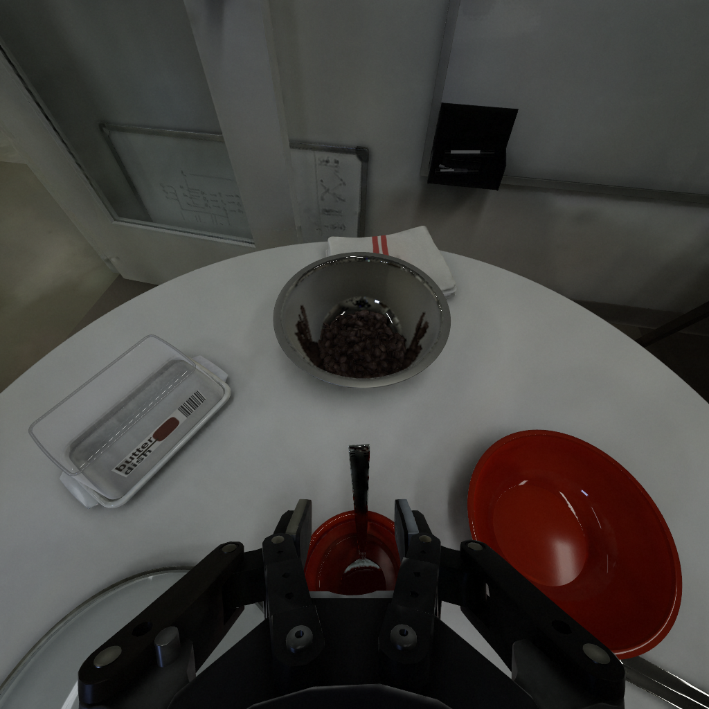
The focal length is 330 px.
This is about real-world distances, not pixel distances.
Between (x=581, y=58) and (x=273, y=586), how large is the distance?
1.16m

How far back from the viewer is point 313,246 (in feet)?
1.80

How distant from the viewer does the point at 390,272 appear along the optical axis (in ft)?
1.39

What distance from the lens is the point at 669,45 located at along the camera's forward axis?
0.72m

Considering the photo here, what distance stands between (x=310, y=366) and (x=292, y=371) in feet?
0.30

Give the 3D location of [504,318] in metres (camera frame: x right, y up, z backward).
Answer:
(0.214, 0.051, -0.463)

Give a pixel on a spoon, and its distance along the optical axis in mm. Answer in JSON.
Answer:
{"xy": [355, 579], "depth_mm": 273}

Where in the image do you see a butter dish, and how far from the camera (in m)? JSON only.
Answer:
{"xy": [115, 413], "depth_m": 0.294}

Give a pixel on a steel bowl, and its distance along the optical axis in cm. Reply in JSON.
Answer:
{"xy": [361, 277], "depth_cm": 43.8}

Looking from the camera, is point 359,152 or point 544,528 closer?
point 544,528

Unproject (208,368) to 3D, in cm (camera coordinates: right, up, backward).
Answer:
(-17.7, -1.6, -39.4)

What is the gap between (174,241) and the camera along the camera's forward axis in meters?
1.25

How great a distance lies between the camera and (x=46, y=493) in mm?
332

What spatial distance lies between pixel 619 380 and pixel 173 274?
1556 mm

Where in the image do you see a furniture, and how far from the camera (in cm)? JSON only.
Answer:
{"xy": [644, 341], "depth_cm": 121.8}

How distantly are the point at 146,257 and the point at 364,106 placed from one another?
1050mm

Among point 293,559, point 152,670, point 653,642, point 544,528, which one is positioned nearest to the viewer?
point 152,670

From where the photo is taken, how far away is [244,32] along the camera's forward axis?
0.69 metres

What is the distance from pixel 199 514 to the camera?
0.32m

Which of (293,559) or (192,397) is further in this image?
(192,397)

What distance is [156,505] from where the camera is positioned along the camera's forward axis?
0.33m
